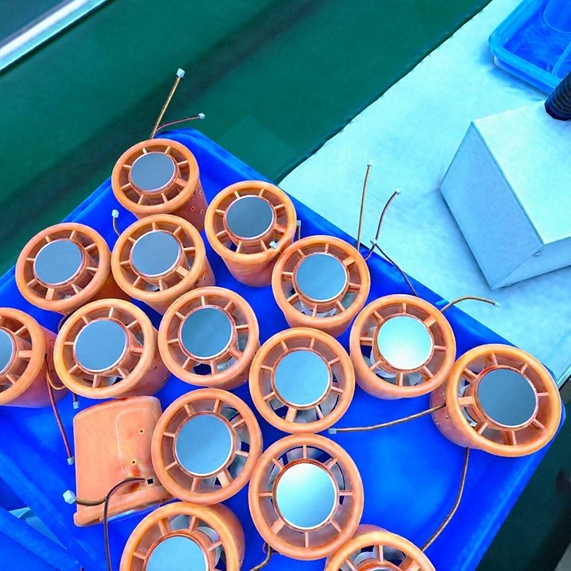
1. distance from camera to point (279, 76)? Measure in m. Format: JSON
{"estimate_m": 0.570}
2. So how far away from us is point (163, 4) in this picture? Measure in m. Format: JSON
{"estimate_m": 0.629}
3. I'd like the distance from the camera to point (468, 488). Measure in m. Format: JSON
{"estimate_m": 0.265}
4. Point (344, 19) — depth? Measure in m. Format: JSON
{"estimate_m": 0.599}
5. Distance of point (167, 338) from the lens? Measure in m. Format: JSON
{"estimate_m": 0.253}
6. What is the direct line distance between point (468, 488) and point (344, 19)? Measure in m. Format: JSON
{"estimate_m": 0.585}
